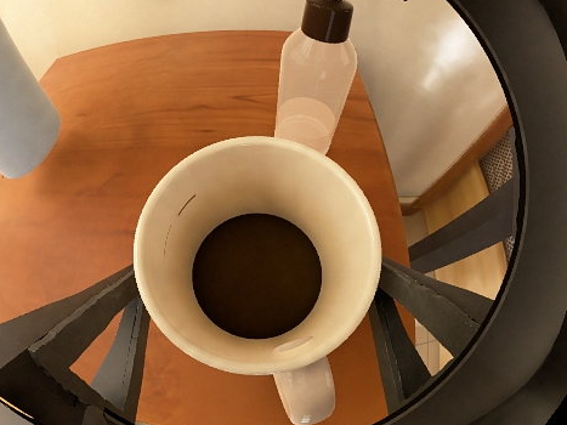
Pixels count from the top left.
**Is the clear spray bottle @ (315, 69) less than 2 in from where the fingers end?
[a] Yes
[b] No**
[b] No

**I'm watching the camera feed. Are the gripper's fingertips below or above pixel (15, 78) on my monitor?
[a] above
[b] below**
[b] below

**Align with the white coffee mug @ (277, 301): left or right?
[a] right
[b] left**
[a] right

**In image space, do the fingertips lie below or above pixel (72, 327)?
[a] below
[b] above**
[b] above

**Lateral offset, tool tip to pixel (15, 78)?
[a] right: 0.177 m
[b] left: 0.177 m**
[b] left: 0.177 m

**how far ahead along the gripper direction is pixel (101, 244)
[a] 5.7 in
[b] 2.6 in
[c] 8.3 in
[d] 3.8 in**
[b] 2.6 in

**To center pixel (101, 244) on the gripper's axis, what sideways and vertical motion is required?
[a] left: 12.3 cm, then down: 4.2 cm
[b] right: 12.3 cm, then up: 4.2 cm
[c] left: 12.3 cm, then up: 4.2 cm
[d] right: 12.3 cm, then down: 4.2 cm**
[a] left: 12.3 cm, then down: 4.2 cm

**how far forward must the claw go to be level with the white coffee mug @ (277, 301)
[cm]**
1.4 cm

